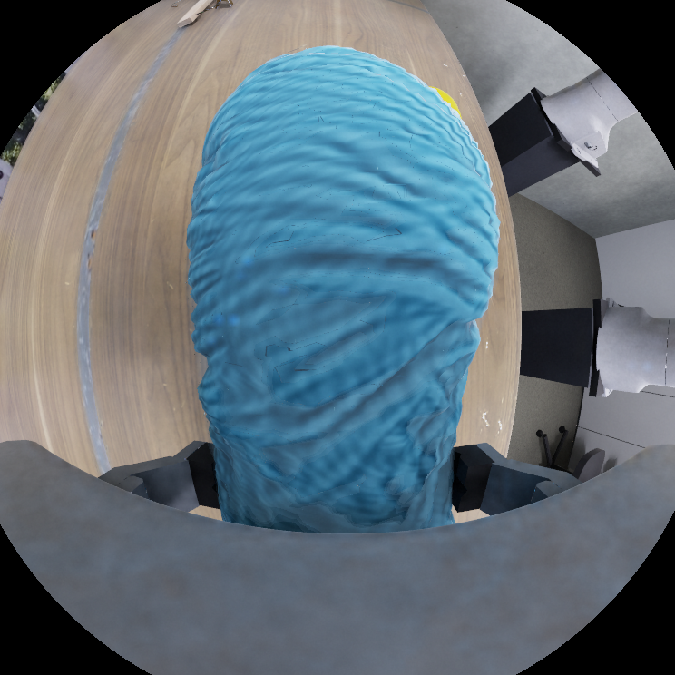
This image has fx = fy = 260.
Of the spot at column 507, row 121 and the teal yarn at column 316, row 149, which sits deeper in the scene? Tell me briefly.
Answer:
Farther: the spot at column 507, row 121
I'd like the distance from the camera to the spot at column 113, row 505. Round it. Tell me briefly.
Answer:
The spot at column 113, row 505 sits about 3 centimetres away.
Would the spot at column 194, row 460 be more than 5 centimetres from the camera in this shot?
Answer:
yep
